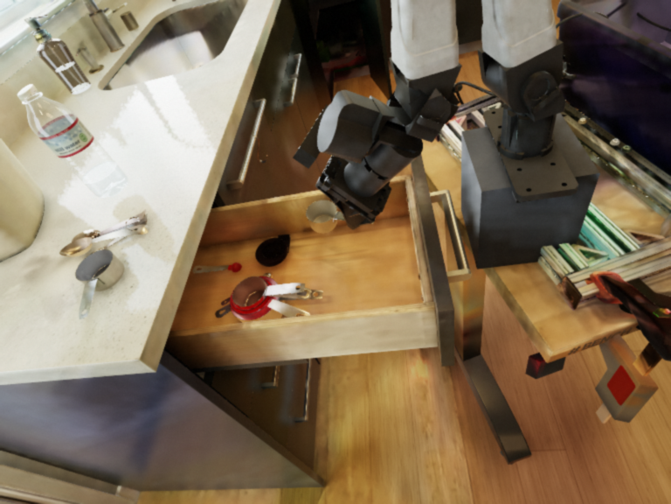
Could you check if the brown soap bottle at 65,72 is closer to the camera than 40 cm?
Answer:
nope
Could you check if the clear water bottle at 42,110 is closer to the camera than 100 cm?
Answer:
yep
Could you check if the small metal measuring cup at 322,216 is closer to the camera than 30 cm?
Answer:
nope
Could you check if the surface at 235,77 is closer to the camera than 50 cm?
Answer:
nope
